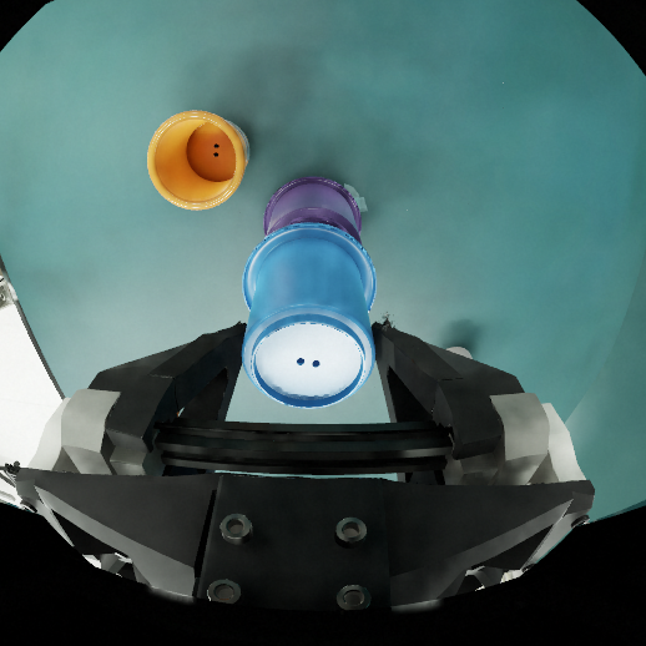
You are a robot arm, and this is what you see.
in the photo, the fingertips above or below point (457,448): above
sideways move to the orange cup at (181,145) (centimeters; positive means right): -9.1
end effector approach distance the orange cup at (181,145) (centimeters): 11.1
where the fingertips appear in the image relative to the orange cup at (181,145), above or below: below
